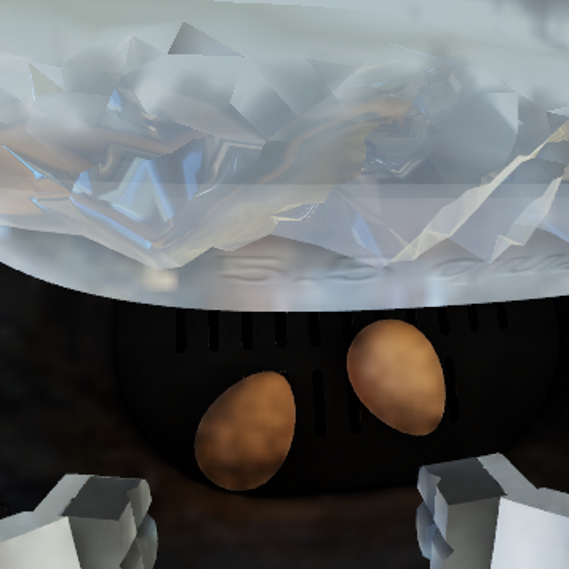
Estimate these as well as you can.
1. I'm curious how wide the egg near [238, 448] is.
around 3.5 centimetres
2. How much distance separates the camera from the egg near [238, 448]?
around 17.4 centimetres
